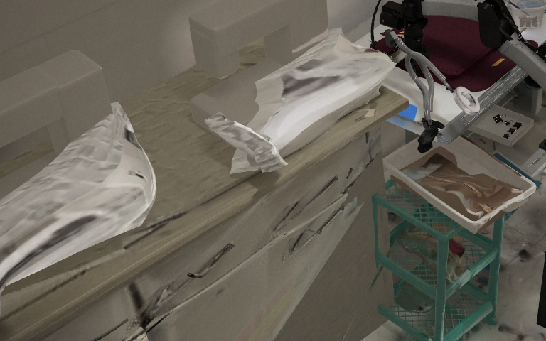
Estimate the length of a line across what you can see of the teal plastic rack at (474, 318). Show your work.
Physical size ≈ 39.7 cm
Edges: (375, 257), (499, 267)
Size in the image = sqrt((499 - 375)^2 + (267 - 257)^2) = 124 px
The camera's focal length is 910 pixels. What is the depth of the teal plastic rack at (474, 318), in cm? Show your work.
Distance from the camera = focal length * physical size / size in the image = 910 * 39.7 / 124 = 291.3 cm
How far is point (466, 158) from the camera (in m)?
2.81
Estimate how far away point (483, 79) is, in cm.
275.2
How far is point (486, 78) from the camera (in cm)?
275.2
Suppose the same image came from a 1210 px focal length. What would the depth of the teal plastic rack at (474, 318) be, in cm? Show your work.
Distance from the camera = focal length * physical size / size in the image = 1210 * 39.7 / 124 = 387.4 cm
